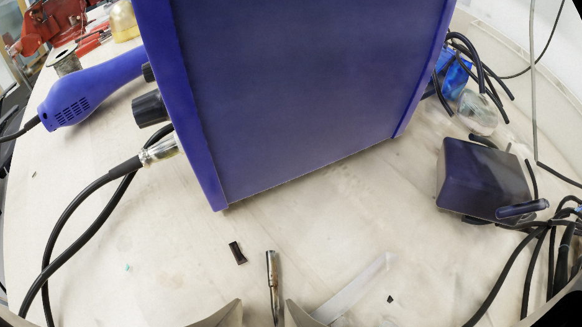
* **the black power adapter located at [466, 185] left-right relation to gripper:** right
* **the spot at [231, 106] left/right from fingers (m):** 0.010 left
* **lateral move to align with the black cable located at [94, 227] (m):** 0.106 left
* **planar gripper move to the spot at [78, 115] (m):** 0.187 left, 0.080 up
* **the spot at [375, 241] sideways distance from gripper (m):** 0.065 right
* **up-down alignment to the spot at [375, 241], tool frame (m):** 0.013 up
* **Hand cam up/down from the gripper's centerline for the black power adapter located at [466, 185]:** up
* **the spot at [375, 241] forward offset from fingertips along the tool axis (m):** 0.029
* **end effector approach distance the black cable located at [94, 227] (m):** 0.023
